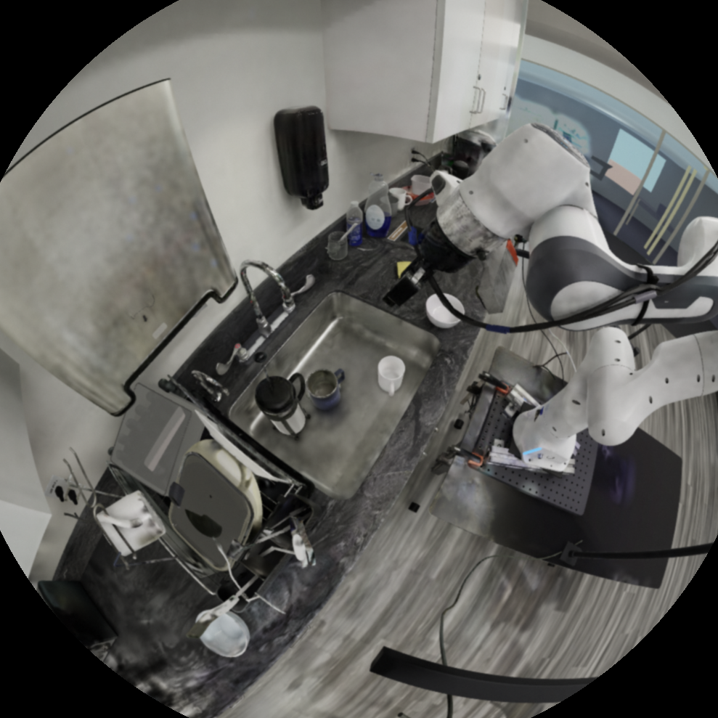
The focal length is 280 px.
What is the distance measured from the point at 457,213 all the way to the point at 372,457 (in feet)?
2.153

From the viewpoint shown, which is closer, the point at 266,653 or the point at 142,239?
the point at 142,239

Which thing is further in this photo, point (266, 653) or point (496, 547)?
point (496, 547)

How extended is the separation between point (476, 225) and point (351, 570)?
1.508 metres

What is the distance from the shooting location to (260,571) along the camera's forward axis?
1.186 ft

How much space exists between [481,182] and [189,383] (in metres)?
0.764

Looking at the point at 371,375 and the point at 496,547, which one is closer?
the point at 371,375

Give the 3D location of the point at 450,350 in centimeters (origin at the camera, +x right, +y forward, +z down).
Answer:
(26.0, 75.3, -2.4)

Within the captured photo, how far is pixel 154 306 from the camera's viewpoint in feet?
0.987

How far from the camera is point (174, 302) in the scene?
0.330 meters

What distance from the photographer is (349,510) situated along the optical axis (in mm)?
544

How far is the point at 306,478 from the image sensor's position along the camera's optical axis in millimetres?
537

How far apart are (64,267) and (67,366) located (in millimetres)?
130

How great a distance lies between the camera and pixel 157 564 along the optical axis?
0.433 metres

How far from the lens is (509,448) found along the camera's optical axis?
2.125 ft

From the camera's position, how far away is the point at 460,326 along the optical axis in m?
0.797

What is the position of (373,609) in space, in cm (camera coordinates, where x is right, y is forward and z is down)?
(7.2, 99.6, 128.1)
